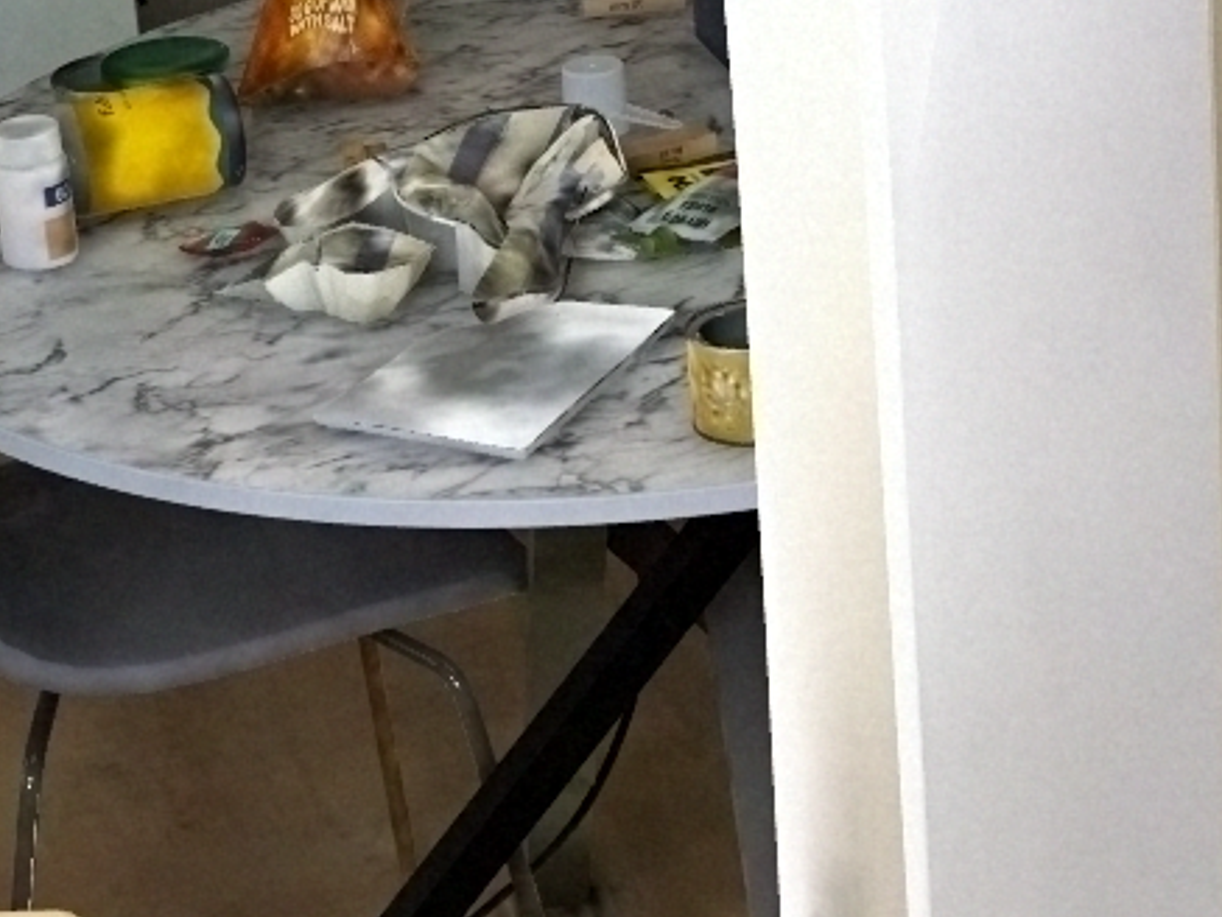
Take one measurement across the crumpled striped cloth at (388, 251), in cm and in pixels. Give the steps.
Physical size ≈ 26.3 cm
Edge pixels: (254, 299), (626, 169)
Size in pixels = √((626 − 254)² + (299 − 169)²) = 394 px
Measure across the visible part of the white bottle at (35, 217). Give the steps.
Physical size ≈ 7.4 cm
Edge pixels: (29, 165), (42, 270)
Size in pixels = √((42 − 29)² + (270 − 165)²) = 106 px
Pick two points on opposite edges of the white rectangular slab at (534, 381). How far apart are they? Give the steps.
Physical size ≈ 20.0 cm
Edge pixels: (349, 430), (645, 352)
Size in pixels = √((645 − 349)² + (430 − 352)²) = 306 px
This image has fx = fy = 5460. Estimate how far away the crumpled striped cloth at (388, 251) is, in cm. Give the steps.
Depth = focal length × physical size / size in pixels = 5460 × 26.3 / 394 = 364.5 cm
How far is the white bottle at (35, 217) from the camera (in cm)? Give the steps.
Depth = focal length × physical size / size in pixels = 5460 × 7.4 / 106 = 381.2 cm
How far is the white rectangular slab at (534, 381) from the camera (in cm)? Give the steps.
Depth = focal length × physical size / size in pixels = 5460 × 20.0 / 306 = 356.9 cm
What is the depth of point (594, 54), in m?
3.928
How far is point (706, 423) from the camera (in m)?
3.284
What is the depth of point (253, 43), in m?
3.913
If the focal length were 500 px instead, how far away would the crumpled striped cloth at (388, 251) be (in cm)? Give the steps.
Depth = focal length × physical size / size in pixels = 500 × 26.3 / 394 = 33.4 cm
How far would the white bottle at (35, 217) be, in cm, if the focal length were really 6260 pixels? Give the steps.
Depth = focal length × physical size / size in pixels = 6260 × 7.4 / 106 = 437.0 cm
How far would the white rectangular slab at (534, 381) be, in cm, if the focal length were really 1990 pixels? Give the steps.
Depth = focal length × physical size / size in pixels = 1990 × 20.0 / 306 = 130.1 cm
